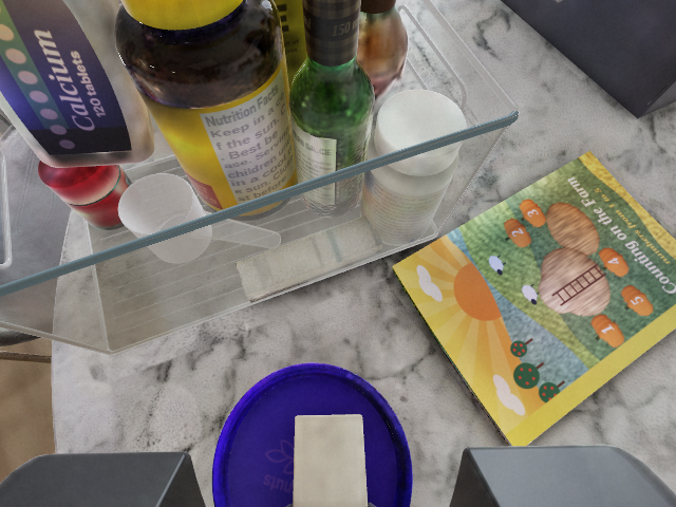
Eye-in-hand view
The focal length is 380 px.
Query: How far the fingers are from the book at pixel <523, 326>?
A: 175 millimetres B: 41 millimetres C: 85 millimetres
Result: A
